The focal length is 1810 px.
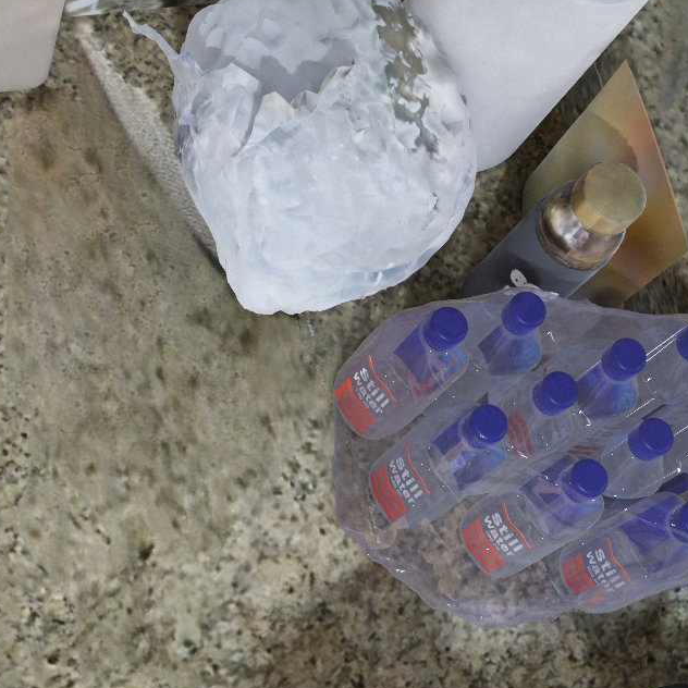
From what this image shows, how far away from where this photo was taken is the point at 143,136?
4.742ft

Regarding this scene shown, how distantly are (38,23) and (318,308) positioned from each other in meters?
0.298

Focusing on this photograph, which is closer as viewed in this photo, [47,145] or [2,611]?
[2,611]

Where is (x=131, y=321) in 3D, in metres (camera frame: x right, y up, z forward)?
(-0.163, 0.017, 1.389)

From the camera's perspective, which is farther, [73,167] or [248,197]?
[73,167]

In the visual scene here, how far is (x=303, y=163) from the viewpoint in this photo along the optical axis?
1269mm

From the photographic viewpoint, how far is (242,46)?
130.2 cm

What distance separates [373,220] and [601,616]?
0.376 m

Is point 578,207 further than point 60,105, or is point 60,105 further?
point 60,105

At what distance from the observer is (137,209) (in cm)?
142.2

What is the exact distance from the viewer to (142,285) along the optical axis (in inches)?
55.17

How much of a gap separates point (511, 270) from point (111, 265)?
307 millimetres

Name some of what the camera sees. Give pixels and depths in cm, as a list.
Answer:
- water bottle [368, 358]: 132.6 cm
- white plastic bag [330, 73]: 126.1 cm

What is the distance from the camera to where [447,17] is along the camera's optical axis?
1.360 m

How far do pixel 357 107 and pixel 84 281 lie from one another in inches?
10.11

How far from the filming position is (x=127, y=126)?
1444 millimetres

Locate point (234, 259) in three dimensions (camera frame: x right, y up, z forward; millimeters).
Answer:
(-80, 62, 1327)

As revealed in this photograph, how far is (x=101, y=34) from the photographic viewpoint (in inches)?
57.70
